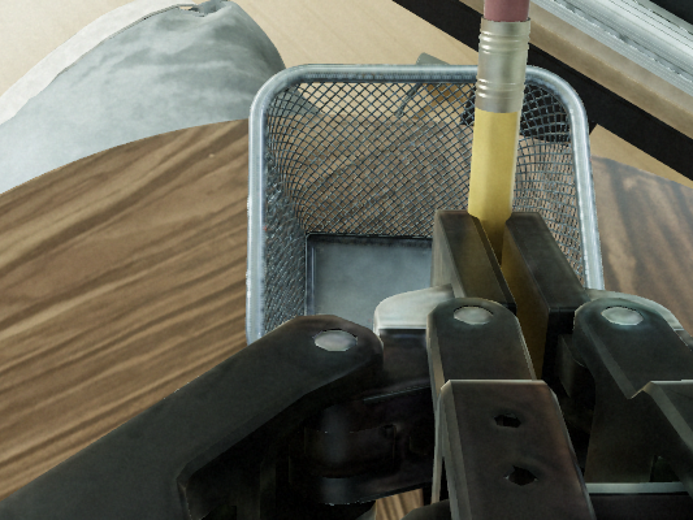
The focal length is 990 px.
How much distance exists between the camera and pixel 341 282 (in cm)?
38.5

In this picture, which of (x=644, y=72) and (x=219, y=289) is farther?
(x=644, y=72)

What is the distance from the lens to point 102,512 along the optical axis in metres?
0.090

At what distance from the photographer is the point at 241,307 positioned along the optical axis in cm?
38.3

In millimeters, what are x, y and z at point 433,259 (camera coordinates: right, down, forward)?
(15, 0, 169)

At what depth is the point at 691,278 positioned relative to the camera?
395 mm

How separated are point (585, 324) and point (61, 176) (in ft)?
1.011

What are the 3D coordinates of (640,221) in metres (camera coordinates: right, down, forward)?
(0.118, -0.015, 0.401)

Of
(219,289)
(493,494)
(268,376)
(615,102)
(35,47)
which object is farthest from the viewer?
(35,47)

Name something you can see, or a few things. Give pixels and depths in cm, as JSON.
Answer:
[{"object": "grey mesh penholder", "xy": [273, 250], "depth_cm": 31.1}, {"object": "yellow pencil", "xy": [488, 185], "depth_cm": 16.0}]

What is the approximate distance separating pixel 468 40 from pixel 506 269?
1.938 feet

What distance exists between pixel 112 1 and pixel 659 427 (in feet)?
4.835

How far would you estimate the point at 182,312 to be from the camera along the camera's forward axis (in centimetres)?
38.1

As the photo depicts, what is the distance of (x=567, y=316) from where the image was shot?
0.443ft

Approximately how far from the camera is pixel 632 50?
64.3 centimetres

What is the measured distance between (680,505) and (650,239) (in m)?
0.316

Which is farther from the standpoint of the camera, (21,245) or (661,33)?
(661,33)

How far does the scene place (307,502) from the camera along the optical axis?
0.419 ft
